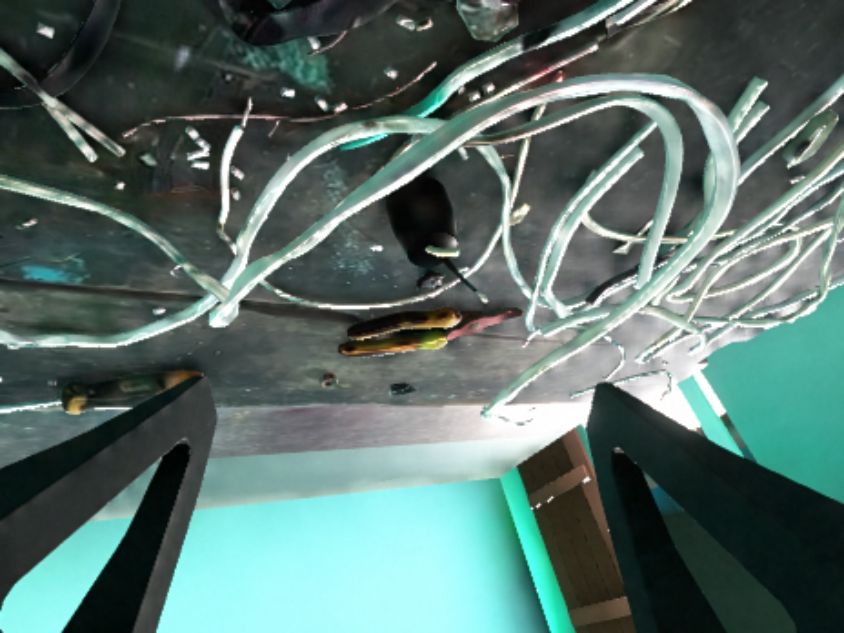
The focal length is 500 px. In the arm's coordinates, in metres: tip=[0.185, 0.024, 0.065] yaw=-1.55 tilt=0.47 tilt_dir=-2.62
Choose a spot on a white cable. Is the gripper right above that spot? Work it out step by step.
White cable: pixel (452, 135)
Where the gripper would land: (353, 207)
Error right in the picture ≈ 0.029 m
Error up in the picture ≈ 0.020 m
Picture right, in the arm's axes = (cos(yaw), sin(yaw)) = (cos(-1.55), sin(-1.55)) = (0.021, -1.000)
Picture up, in the arm's axes = (-sin(yaw), cos(yaw)) = (1.000, 0.021)
Move = error right * picture right + error up * picture up = 0.029 * (0.021, -1.000) + 0.020 * (1.000, 0.021) = (0.021, -0.029) m
Target = tip + move = (0.185, 0.024) + (0.021, -0.029) = (0.206, -0.005) m
Distance to move = sqrt(0.021^2 + (-0.029)^2) = 0.036 m
Lined up (within 0.02 m)? 0.036 >= 0.02, so no
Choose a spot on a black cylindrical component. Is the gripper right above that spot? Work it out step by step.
Black cylindrical component: pixel (422, 233)
Where the gripper would land: (353, 207)
Error right in the picture ≈ 0.045 m
Error up in the picture ≈ -0.104 m
Picture right, in the arm's axes = (cos(yaw), sin(yaw)) = (cos(-1.55), sin(-1.55)) = (0.021, -1.000)
Picture up, in the arm's axes = (-sin(yaw), cos(yaw)) = (1.000, 0.021)
Move = error right * picture right + error up * picture up = 0.045 * (0.021, -1.000) + (-0.104) * (1.000, 0.021) = (-0.103, -0.047) m
Target = tip + move = (0.185, 0.024) + (-0.103, -0.047) = (0.082, -0.023) m
Distance to move = sqrt((-0.103)^2 + (-0.047)^2) = 0.113 m
Lined up (within 0.02 m)? 0.113 >= 0.02, so no
